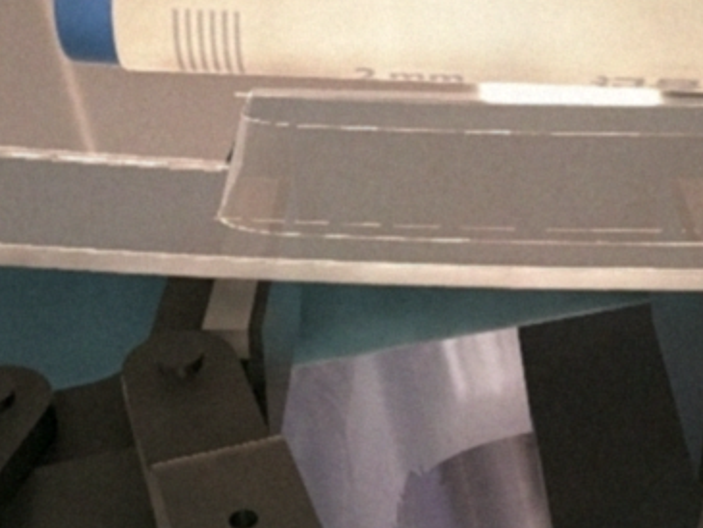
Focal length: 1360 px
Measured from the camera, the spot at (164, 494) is 4.7 inches away.
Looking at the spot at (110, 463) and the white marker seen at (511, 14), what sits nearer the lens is the spot at (110, 463).
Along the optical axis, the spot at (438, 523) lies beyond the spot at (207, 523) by 18.4 inches.
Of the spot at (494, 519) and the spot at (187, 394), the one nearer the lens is the spot at (187, 394).
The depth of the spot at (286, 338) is 6.8 inches.
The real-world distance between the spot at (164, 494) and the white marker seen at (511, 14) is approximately 3.0 inches.
